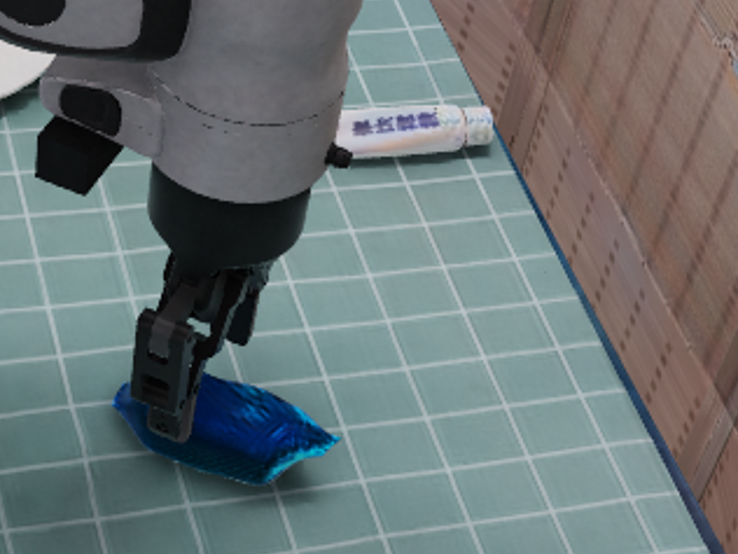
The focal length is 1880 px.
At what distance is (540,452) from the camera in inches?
40.74

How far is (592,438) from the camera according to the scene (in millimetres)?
1046

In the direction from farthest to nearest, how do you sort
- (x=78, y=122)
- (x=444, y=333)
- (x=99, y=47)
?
(x=444, y=333) → (x=78, y=122) → (x=99, y=47)

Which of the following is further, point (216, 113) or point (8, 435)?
point (8, 435)

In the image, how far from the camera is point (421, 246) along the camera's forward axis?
1.146 meters

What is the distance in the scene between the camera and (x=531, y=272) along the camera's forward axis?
1.141m

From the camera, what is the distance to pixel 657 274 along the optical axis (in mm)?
1707

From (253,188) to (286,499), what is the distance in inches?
8.79

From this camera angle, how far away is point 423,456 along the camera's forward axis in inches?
40.25

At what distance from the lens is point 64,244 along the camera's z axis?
3.626 feet

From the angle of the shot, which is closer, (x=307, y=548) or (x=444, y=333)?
(x=307, y=548)

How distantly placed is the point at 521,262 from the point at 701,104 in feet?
1.712

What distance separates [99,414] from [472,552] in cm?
21.3

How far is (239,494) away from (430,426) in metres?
0.119

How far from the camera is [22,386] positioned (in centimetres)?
102.1

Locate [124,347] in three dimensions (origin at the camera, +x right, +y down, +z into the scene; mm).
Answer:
(-135, 39, 1051)

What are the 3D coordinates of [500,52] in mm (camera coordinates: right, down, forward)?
(139, -236, 1981)

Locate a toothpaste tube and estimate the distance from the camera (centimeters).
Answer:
[360,136], 118.5 centimeters
